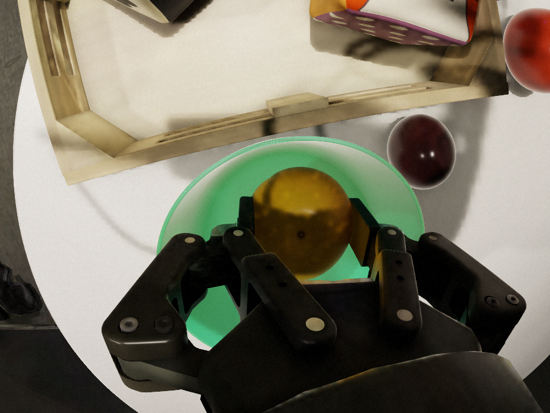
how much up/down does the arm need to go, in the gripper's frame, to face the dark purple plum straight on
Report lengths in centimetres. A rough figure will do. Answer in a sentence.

In the tool frame, the up-or-down offset from the tool line to the dark purple plum is 3 centimeters up.

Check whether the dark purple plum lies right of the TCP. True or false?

True.

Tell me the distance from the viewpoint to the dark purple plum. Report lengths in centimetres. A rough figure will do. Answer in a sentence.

From the viewpoint of this photo, the dark purple plum is 18 centimeters away.

